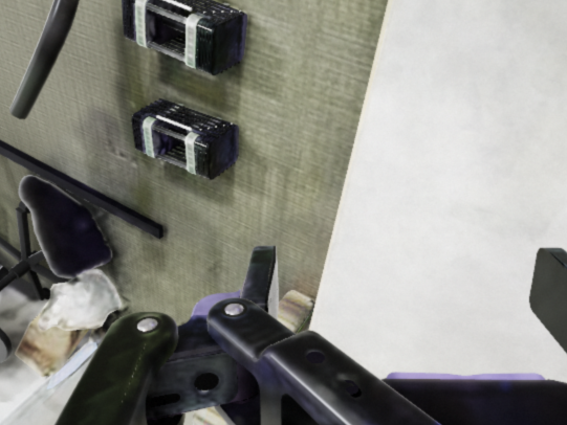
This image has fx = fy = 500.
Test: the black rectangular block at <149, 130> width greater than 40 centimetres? Nope
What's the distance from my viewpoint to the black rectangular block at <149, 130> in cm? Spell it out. One hundred fifty-nine centimetres
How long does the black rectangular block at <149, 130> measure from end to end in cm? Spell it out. Thirty-six centimetres
